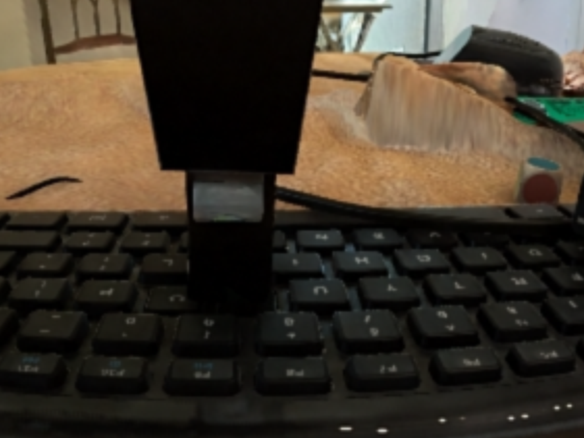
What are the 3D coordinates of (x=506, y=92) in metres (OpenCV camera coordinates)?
(0.122, -0.070, 0.319)

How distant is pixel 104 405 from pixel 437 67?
10.74 inches

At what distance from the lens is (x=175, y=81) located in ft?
0.30

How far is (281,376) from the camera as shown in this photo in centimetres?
12.0

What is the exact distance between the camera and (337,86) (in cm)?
47.4

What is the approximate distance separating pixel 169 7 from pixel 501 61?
366 mm

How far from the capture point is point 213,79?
0.09m

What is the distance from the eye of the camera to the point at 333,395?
11.9 cm

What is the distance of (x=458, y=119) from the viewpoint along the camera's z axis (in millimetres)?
318

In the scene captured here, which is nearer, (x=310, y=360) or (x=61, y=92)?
(x=310, y=360)

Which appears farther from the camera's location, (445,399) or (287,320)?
(287,320)

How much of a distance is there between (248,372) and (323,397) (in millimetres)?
18

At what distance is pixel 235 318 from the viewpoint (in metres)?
0.14

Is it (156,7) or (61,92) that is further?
(61,92)

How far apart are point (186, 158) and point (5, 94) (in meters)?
0.32

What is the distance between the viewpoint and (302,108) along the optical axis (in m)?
0.10

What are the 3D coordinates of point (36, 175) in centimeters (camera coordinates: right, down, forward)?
(-12.8, -2.1, 28.0)
